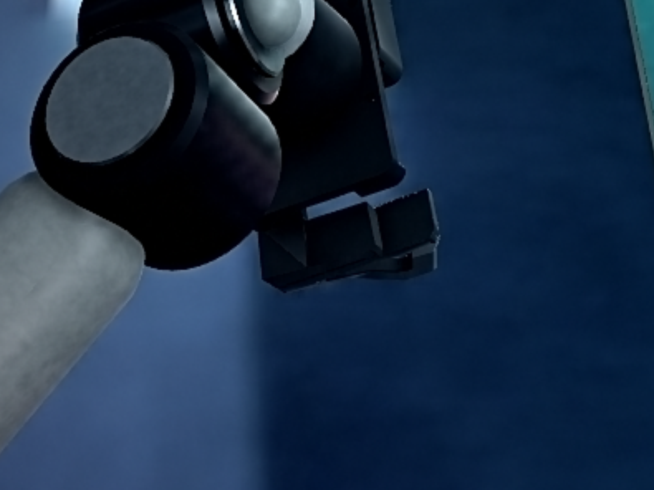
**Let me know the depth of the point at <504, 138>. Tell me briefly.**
Somewhere near 8.3 feet.

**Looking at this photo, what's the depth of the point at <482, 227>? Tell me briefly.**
8.1 feet, roughly.

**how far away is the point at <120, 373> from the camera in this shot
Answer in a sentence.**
The depth is 7.8 feet.

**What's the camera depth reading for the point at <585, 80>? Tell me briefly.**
About 8.5 feet.

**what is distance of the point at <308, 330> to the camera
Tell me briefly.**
Roughly 7.9 feet.

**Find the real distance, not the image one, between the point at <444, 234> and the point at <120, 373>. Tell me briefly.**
Close to 1.0 feet.

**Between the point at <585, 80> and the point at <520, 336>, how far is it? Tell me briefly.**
Roughly 1.1 feet in a straight line.

